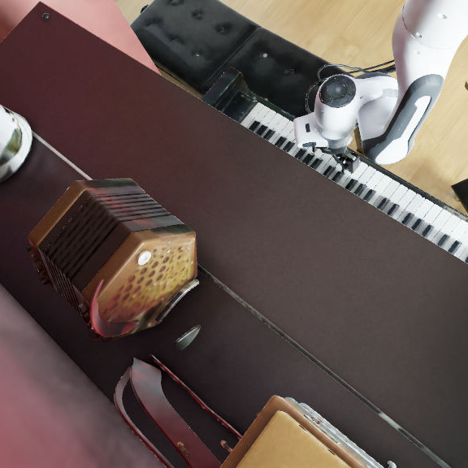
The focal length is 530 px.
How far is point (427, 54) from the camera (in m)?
0.839
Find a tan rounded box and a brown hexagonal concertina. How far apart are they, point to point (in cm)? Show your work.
Tan rounded box: pixel (270, 444), depth: about 40.5 cm
Brown hexagonal concertina: pixel (123, 249), depth: about 58.7 cm
Gap across the image: about 21.4 cm
Depth gap = 58.7 - 40.5 = 18.2 cm
Distance = sqrt(gap across the image^2 + depth gap^2) = sqrt(21.4^2 + 18.2^2) = 28.1 cm
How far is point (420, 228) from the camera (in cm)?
124.7
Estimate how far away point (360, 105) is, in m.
1.050
